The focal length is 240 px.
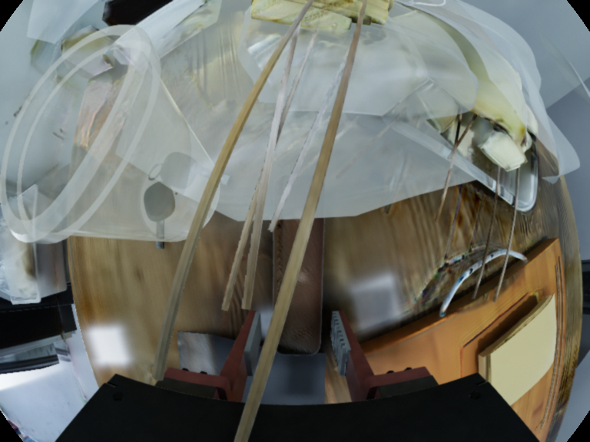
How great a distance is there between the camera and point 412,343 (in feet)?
0.446

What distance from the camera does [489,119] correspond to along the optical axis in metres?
0.142

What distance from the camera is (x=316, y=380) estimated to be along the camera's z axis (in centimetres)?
14.2

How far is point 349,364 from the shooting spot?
102 millimetres

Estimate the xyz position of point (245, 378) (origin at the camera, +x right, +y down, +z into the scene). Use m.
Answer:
(-0.025, 0.079, 0.102)

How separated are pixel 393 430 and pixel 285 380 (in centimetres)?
11.6

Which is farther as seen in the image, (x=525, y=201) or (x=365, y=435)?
(x=525, y=201)

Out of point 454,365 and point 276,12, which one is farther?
point 454,365

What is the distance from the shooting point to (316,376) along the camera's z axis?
142 mm

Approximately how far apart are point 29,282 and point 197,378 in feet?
2.224

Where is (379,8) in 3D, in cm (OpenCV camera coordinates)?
(5.6, -14.2, 10.9)

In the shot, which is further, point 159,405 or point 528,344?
point 528,344

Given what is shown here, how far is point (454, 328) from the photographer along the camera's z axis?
0.448ft

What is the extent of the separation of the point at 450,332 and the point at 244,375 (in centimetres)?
14.2

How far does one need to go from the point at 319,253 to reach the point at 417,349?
9.8cm

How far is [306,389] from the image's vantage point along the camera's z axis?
14.1cm

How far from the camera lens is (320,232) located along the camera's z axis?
148mm
